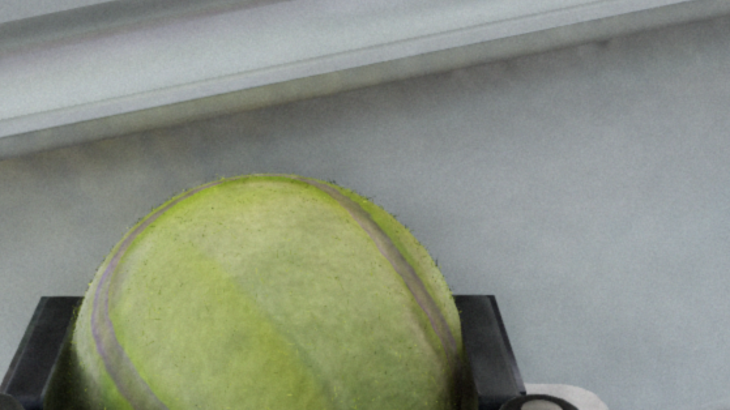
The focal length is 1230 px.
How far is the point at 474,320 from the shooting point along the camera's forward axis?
0.647 ft

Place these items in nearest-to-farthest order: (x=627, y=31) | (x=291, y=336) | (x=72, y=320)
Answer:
1. (x=291, y=336)
2. (x=72, y=320)
3. (x=627, y=31)

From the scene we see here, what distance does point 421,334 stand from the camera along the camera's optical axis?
0.592 ft

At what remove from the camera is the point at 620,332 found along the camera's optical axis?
25.8cm

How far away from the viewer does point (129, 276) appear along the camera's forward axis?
0.181 metres

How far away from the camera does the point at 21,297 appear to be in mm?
251

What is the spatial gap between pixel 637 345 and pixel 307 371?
0.110 metres

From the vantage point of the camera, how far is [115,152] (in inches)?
9.94

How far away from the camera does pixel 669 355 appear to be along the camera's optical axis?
25.8cm

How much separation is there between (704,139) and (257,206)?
11.6 centimetres

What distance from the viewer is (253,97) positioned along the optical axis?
8.81 inches

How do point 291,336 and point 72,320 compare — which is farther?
point 72,320

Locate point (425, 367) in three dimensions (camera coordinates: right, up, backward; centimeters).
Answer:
(0.9, -2.4, -18.0)

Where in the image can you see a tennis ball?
(328, 406)

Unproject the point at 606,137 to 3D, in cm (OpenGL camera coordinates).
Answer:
(5.0, 1.4, -25.8)

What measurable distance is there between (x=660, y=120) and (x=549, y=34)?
1.98 inches

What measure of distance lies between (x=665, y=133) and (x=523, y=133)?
2.9 cm

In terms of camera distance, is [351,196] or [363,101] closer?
[351,196]
